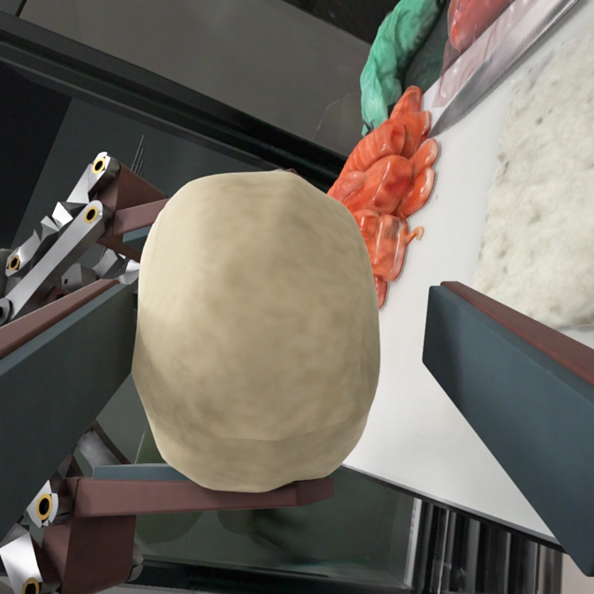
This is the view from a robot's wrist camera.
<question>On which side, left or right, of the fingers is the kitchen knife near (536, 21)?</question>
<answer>My answer: right.</answer>
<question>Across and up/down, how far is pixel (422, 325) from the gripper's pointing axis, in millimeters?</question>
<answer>To line the gripper up with pixel (422, 325) in its own frame, it should move 114 millimeters to the right and 84 millimeters down.</answer>
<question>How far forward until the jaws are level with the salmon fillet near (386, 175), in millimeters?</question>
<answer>319 millimeters in the pointing direction.</answer>
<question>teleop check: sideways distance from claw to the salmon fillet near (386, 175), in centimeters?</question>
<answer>It comes to 10.0 centimeters to the right.</answer>
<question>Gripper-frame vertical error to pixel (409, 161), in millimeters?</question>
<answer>The gripper's vertical error to pixel (409, 161), expressed in its own frame, is 47 millimeters up.</answer>
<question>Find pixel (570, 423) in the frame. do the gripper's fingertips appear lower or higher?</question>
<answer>In the frame, the gripper's fingertips appear higher than pixel (570, 423).</answer>
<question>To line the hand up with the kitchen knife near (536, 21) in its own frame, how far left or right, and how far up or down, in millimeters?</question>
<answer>Shift 189 millimeters to the right and 143 millimeters up.</answer>
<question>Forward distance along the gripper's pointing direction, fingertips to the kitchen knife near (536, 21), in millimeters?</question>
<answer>248 millimeters.</answer>
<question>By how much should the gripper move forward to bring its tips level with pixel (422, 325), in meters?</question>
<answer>I'd say 0.225 meters.</answer>
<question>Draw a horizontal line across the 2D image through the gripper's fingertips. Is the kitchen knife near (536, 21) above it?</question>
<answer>Yes.</answer>
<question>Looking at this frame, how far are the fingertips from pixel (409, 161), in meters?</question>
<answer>Something like 0.355 meters.</answer>
